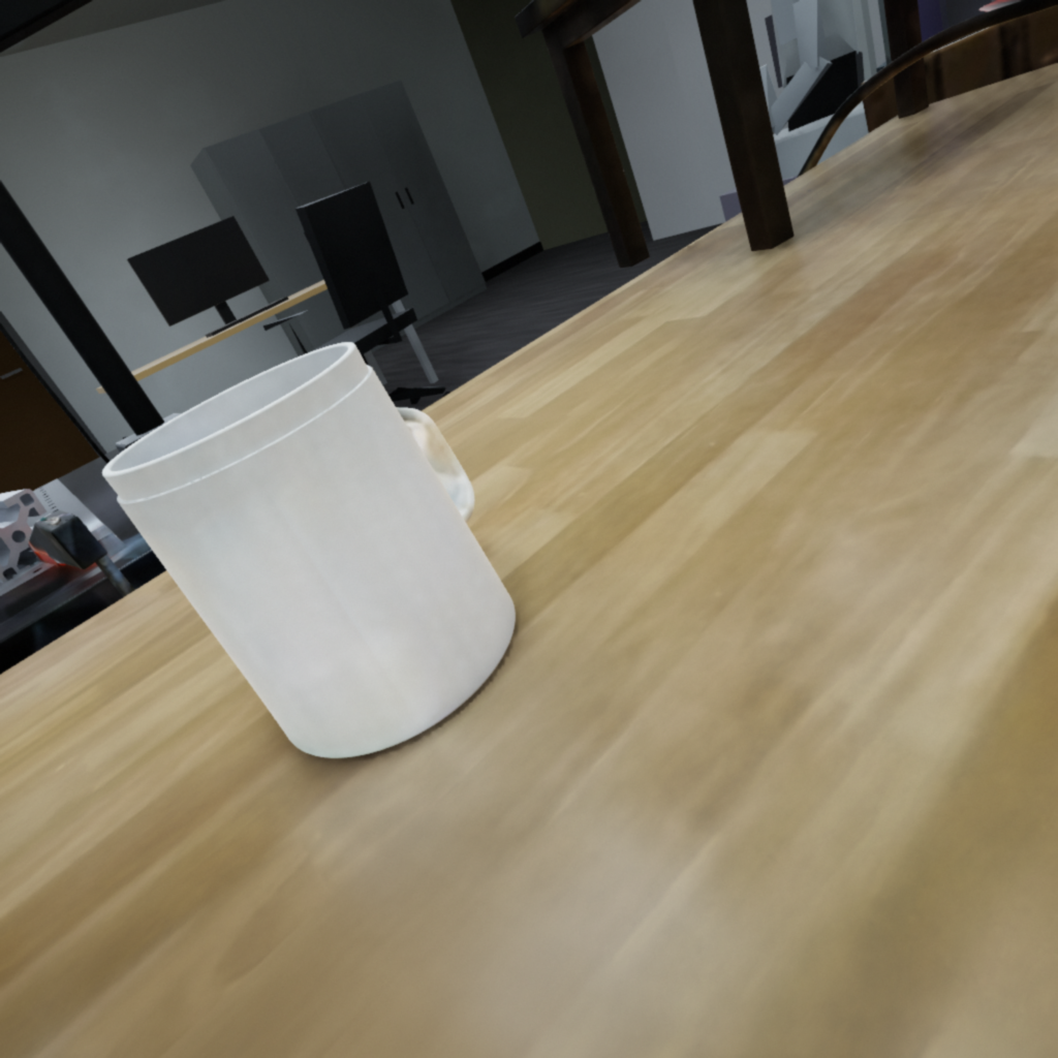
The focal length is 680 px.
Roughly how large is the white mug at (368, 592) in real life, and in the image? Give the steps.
Real size ≈ 10.7 cm
Edges: (224, 390), (453, 710)
Size in pixels = √((453 − 224)² + (710 − 390)²) = 393 px
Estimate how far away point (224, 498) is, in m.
0.136
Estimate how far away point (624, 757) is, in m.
0.135
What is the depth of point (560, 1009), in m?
0.100
